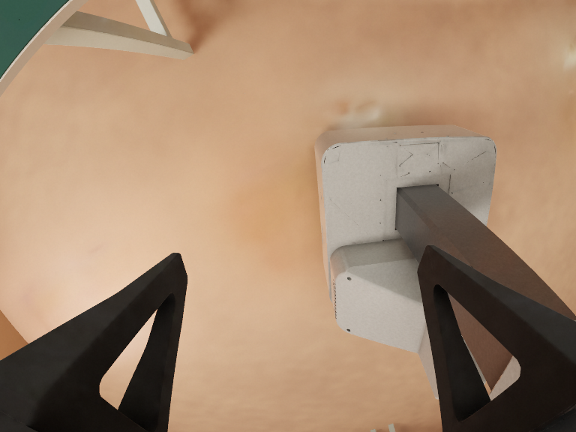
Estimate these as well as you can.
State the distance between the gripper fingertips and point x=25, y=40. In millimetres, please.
284

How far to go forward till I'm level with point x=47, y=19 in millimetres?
134

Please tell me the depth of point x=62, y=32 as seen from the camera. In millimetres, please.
263

